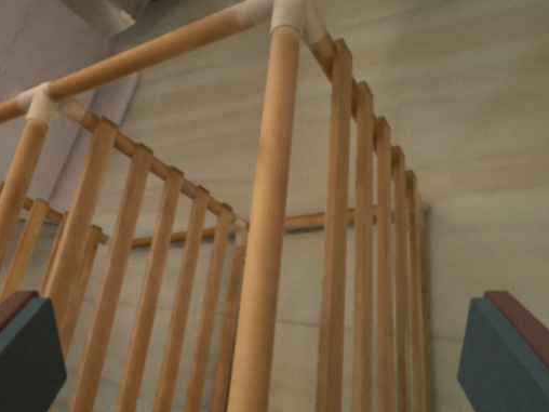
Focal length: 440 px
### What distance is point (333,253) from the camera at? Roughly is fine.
26 cm from the camera.

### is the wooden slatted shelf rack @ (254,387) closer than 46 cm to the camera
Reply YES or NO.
YES

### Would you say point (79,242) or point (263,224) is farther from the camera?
That would be point (79,242).

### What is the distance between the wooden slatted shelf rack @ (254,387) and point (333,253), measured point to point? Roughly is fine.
approx 10 cm

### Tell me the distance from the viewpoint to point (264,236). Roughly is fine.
Around 21 cm.

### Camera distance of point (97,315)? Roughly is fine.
Approximately 41 cm.

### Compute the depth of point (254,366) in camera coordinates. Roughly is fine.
19 cm or so.

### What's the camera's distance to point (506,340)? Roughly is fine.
7 cm, roughly.

